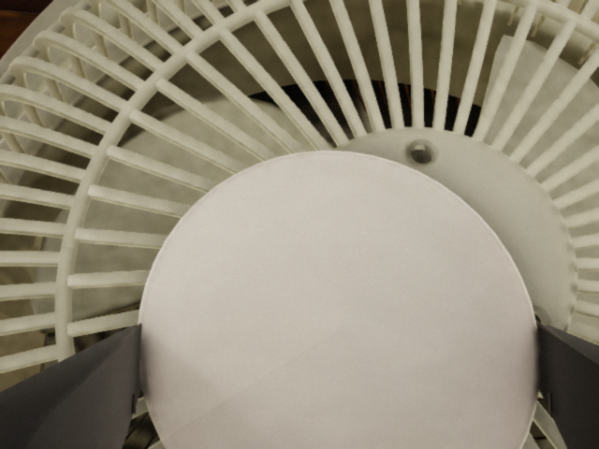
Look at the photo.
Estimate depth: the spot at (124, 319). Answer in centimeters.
10.8 centimetres
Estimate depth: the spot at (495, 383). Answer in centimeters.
8.1 centimetres
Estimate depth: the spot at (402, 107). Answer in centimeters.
25.2 centimetres
